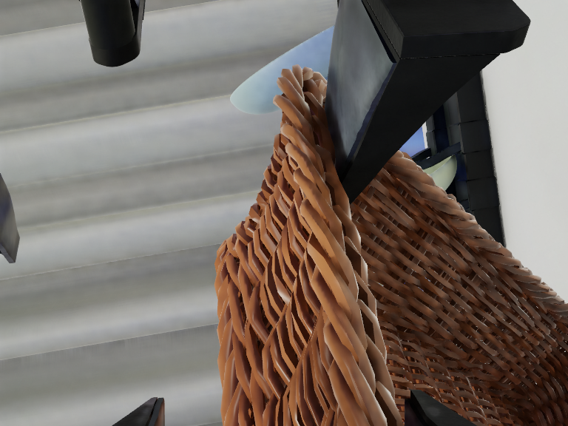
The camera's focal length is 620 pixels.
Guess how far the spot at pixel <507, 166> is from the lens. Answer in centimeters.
47.4 centimeters
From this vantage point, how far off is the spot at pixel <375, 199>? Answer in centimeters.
23.8 centimeters
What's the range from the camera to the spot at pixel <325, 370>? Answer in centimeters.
13.3 centimeters
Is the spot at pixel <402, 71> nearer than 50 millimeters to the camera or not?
Nope
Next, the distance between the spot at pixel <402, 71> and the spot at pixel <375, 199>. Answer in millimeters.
116 millimeters
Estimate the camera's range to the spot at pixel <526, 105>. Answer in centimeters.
42.1 centimeters
